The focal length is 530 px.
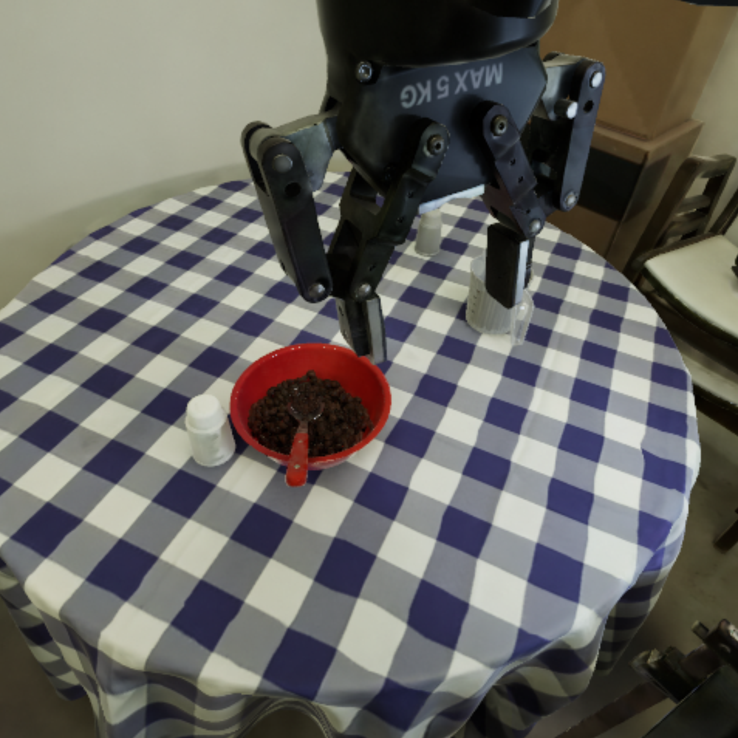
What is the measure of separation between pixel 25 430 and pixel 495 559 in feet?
1.626

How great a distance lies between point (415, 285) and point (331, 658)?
1.685ft

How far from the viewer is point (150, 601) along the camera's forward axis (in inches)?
17.67

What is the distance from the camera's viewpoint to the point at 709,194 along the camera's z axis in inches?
49.41

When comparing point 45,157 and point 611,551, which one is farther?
point 45,157

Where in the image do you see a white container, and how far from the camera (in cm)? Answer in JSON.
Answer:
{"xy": [201, 418], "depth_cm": 50.1}

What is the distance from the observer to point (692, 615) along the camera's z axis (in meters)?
1.194

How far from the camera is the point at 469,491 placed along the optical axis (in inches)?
21.04

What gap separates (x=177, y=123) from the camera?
1011mm

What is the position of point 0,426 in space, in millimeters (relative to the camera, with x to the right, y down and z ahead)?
(-388, 59, 569)

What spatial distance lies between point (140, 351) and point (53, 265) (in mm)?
252

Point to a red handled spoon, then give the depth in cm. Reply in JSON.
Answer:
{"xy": [300, 446], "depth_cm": 48.4}

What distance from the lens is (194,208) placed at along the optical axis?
0.918m

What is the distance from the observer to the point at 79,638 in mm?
442

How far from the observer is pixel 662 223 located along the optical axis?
1.134m

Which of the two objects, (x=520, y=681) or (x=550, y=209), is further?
(x=520, y=681)

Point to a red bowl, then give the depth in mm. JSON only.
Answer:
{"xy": [338, 364], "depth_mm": 602}

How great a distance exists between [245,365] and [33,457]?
0.764 feet

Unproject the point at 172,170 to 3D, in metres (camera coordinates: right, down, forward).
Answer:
(-0.396, -0.402, 1.059)
